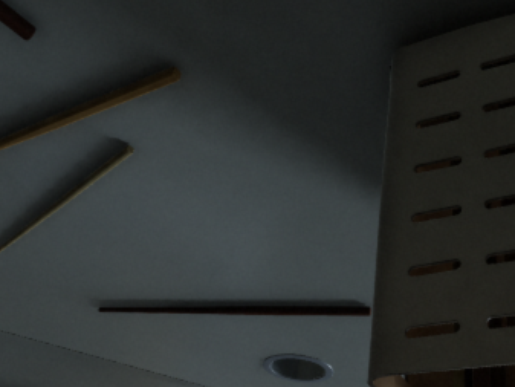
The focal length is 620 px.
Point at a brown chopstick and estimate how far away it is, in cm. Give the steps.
Pixel: (243, 311)
Edges: (99, 311), (370, 311)
Size in pixels = 370 - 99 = 271 px
Actual size ~ 24.8 cm
Depth = focal length * actual size / size in pixels = 620 * 24.8 / 271 = 56.7 cm
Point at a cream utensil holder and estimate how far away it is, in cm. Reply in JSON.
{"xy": [407, 198], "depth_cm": 23.4}
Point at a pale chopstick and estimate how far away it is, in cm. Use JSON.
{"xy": [87, 182], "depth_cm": 39.4}
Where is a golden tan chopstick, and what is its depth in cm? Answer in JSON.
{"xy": [118, 98], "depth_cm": 32.6}
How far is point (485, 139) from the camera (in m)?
0.233
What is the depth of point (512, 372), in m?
0.229
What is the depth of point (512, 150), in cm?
25.6
